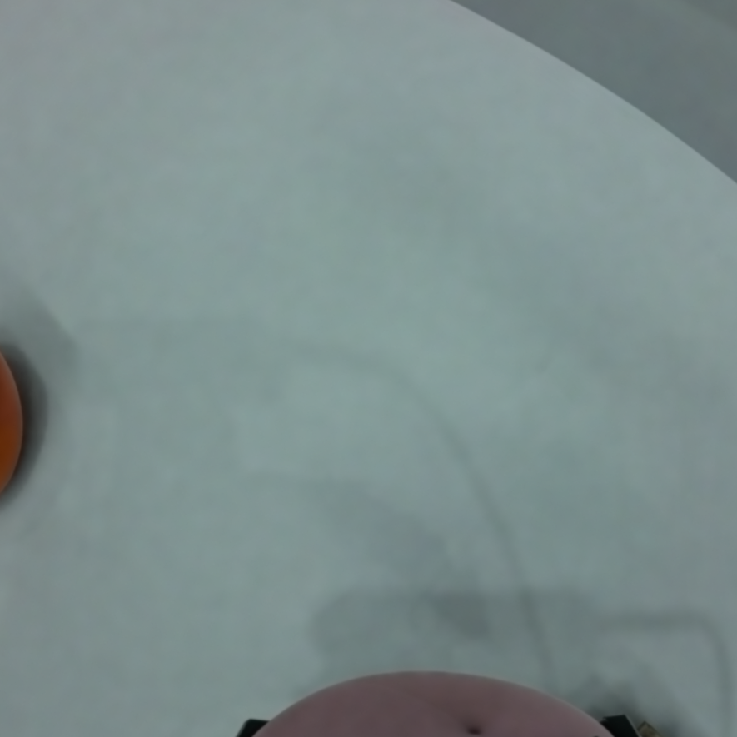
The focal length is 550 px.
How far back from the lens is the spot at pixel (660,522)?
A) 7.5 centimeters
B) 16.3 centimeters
B
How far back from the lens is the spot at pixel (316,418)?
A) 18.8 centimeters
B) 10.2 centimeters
A
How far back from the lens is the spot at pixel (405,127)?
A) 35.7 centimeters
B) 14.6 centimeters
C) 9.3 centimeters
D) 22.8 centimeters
D
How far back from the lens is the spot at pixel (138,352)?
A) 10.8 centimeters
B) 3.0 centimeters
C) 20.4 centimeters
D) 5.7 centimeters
C
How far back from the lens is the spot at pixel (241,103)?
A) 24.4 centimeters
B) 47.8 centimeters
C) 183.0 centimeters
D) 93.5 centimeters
A
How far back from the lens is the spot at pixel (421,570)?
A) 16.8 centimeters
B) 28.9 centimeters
A
